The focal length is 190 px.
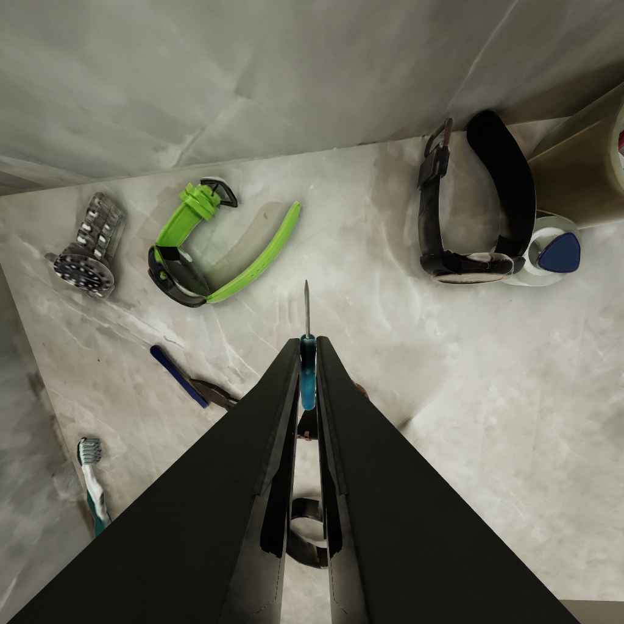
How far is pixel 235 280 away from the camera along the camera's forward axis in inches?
6.19

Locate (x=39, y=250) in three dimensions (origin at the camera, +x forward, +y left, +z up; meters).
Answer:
(0.187, 0.269, 0.061)

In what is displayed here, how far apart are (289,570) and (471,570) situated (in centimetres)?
38.4

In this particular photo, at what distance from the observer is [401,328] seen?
18.1 cm

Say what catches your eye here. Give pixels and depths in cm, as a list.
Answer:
- cutting pliers (222, 400): 19.6 cm
- blue triangular pick (560, 248): 14.2 cm
- black watch (520, 217): 13.8 cm
- blue mini screwdriver (306, 354): 8.1 cm
- bracelet watch (103, 236): 16.9 cm

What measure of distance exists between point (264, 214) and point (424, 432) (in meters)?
0.270

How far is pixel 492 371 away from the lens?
183 mm

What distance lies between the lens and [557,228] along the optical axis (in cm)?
14.2

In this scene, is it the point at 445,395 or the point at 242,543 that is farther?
the point at 445,395

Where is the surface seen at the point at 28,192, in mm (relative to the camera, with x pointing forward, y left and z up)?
(178, 265, 112)

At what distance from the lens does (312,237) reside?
170 millimetres

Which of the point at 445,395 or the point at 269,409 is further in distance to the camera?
the point at 445,395

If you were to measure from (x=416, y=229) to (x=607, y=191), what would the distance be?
101 mm

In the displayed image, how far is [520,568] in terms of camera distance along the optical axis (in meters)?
0.020

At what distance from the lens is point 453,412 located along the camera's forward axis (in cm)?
19.3

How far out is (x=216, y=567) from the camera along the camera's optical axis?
0.065 ft

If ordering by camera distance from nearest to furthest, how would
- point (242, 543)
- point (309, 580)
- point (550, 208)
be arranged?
point (242, 543) → point (550, 208) → point (309, 580)

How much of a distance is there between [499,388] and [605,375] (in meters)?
0.093
